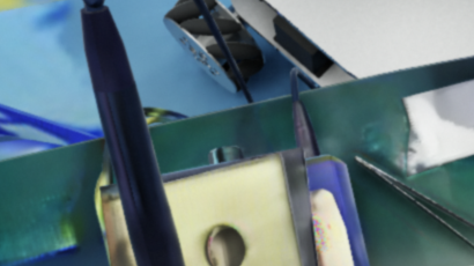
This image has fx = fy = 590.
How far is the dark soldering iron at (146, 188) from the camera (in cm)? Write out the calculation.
True size: about 1.2 cm
Edge pixels: (120, 196), (162, 184)
Size in pixels = sqrt((162 - 120)^2 + (196 - 184)^2) = 44 px
Distance = focal length * true size / size in pixels = 590 * 1.2 / 44 = 16.1 cm
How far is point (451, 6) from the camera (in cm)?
83.7
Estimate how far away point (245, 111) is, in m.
0.383
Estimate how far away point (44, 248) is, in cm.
37.3
